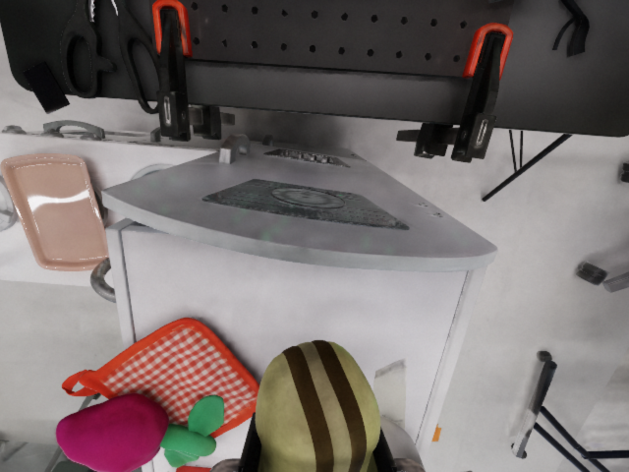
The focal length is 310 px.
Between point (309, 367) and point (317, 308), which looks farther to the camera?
point (317, 308)

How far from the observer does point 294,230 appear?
17.1cm

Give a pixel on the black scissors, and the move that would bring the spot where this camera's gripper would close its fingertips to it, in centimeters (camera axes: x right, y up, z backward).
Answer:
[67,44], offset (-21.6, 26.0, -11.0)

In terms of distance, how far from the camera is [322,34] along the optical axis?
263 millimetres

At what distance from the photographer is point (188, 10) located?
25.3 cm

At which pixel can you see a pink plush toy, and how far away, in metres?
[121, 419], 0.214 metres

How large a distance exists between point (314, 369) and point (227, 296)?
115 mm

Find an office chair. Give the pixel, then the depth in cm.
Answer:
(598,273), 107.5 cm

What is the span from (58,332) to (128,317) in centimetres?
136.5

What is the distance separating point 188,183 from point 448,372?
24.8cm

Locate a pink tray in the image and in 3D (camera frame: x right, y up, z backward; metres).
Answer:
[67,197], at (-0.449, 0.070, -0.541)

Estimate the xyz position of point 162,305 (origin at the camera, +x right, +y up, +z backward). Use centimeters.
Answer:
(-11.1, -5.1, -22.1)

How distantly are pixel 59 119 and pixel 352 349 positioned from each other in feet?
3.818

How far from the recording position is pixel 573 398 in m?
1.356

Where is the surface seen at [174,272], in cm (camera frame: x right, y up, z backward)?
(-9.8, -2.6, -21.2)

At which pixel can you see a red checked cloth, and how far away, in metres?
(189, 348), 0.226 metres

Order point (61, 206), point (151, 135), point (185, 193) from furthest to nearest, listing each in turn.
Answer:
point (151, 135) → point (61, 206) → point (185, 193)

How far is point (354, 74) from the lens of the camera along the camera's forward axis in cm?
28.6

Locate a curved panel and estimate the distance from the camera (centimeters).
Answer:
(225,196), 20.8 centimeters

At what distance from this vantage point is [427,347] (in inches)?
9.38

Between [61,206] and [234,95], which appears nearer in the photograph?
[234,95]

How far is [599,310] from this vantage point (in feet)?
3.950

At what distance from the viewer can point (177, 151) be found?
0.547m
